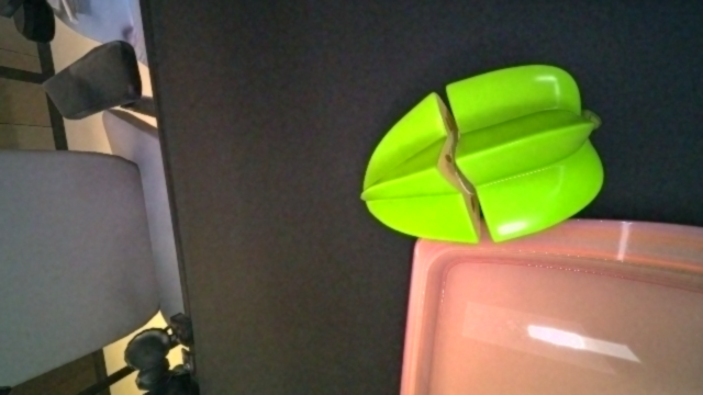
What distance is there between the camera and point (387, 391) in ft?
0.46

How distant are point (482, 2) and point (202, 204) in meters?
0.21

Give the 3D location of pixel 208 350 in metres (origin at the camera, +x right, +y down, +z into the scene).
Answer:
(-0.125, 0.134, 0.222)

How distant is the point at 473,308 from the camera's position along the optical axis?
0.364 ft

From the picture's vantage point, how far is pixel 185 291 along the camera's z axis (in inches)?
9.03

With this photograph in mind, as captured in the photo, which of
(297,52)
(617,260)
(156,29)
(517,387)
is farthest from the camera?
(156,29)

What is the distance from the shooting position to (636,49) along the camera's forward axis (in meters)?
0.08

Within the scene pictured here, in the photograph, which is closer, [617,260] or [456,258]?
[617,260]

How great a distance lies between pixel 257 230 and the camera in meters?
0.17

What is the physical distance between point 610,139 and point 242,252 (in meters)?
0.20

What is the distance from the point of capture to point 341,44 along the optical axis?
0.13 metres

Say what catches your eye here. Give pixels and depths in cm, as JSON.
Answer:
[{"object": "light green oval toy", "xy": [522, 117], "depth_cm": 6.9}]

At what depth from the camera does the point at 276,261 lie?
16.8cm

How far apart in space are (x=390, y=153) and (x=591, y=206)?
0.240 ft

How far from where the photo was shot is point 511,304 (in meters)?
0.10

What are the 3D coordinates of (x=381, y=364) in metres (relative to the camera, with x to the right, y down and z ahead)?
(0.017, 0.092, 0.140)

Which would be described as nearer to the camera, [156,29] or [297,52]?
[297,52]
